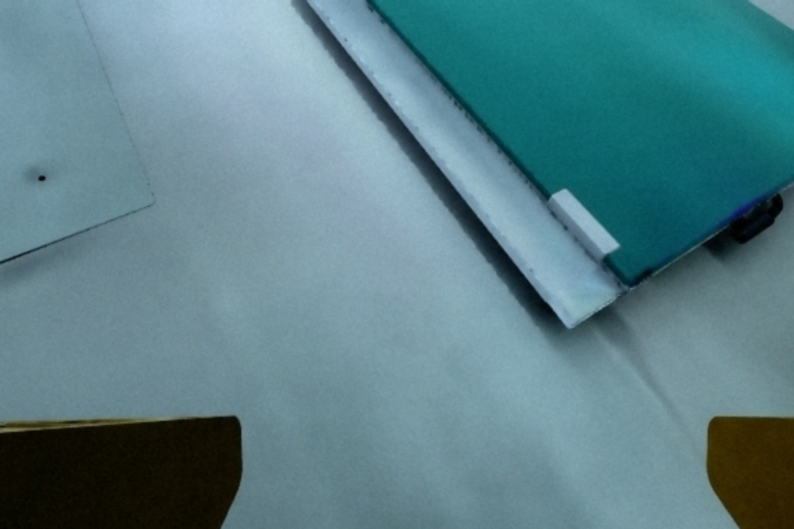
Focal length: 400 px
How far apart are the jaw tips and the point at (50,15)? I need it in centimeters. 38.6
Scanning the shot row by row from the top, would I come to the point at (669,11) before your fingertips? yes
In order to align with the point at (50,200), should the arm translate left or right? left
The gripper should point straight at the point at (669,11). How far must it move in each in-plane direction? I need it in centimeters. right: 15.1 and up: 19.5
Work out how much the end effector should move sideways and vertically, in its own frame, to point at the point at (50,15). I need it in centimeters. left: 26.5 and up: 19.3
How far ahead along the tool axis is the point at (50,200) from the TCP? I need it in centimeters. 12.8
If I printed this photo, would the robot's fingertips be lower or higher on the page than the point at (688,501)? higher
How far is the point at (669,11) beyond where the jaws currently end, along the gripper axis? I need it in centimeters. 20.2
